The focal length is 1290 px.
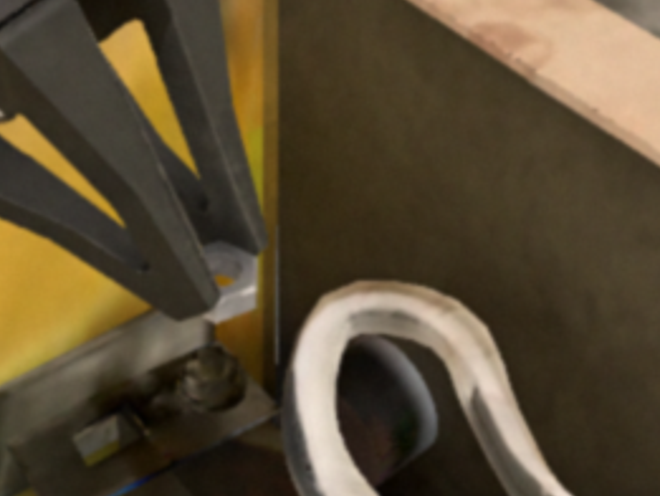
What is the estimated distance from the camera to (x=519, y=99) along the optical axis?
1.216ft

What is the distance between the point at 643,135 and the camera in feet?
1.08

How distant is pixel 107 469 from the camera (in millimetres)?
462

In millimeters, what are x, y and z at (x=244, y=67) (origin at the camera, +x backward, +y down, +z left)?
(-458, -65, 31)

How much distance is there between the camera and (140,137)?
260mm

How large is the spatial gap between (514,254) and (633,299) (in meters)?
0.05

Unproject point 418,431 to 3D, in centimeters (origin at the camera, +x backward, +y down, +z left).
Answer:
(-48.1, 6.8, -3.3)

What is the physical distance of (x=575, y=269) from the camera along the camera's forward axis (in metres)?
0.38

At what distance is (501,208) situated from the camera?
0.40 m

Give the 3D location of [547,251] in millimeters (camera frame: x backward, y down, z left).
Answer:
(-390, 1, -66)

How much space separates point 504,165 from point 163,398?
17.2cm

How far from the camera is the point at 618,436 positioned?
40.1 cm

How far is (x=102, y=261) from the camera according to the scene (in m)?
0.29

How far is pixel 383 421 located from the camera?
1.545 feet
